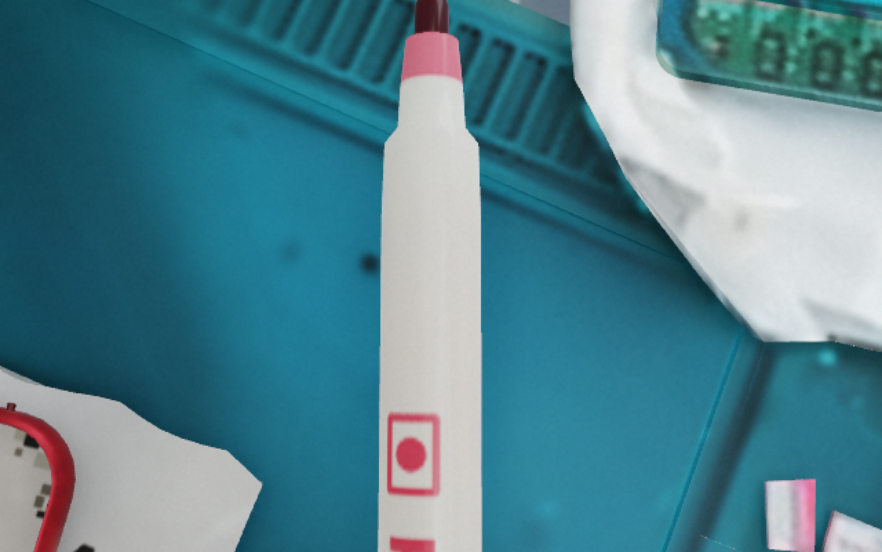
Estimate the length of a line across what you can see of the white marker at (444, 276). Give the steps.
Real span ≈ 1.2 cm
Edges: (380, 276), (480, 276)
Apparent span = 480 - 380 = 100 px
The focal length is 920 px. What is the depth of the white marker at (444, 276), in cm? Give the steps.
Distance = focal length · real span / apparent span = 920 · 1.2 / 100 = 11.0 cm
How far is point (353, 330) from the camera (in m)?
0.158
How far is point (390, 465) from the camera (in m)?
0.105
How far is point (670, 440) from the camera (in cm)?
15.7
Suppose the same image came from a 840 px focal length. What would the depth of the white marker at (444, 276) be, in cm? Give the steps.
Distance = focal length · real span / apparent span = 840 · 1.2 / 100 = 10.1 cm
